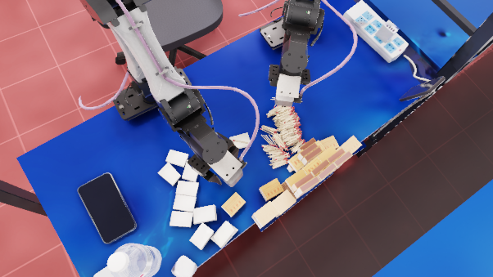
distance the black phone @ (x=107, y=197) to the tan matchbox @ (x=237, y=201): 314 millimetres
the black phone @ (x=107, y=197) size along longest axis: 159 millimetres
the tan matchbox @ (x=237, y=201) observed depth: 903 millimetres
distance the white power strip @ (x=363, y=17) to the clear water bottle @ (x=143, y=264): 931 millimetres
